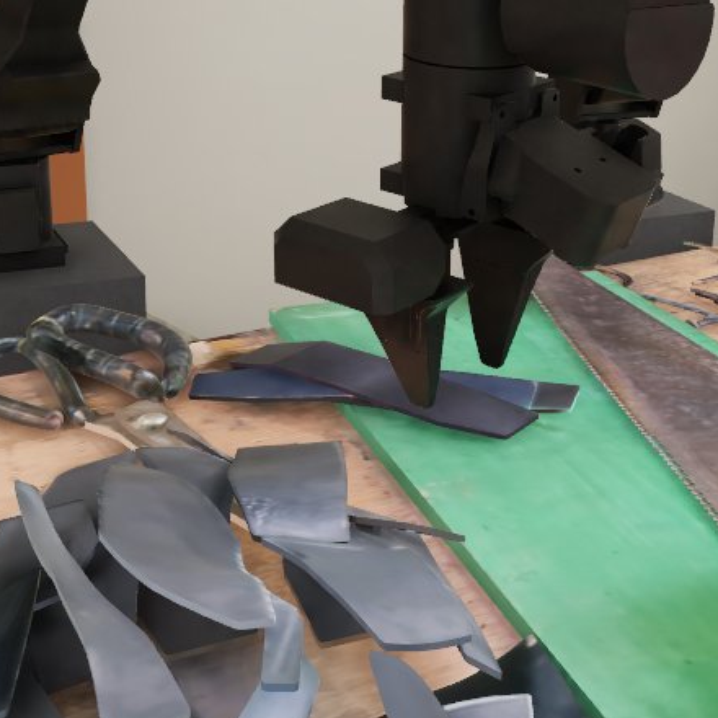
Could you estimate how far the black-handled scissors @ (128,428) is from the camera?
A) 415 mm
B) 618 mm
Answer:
B) 618 mm
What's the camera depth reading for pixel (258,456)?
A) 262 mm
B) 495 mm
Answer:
B) 495 mm
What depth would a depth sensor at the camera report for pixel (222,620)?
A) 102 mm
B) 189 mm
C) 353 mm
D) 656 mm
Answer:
C) 353 mm
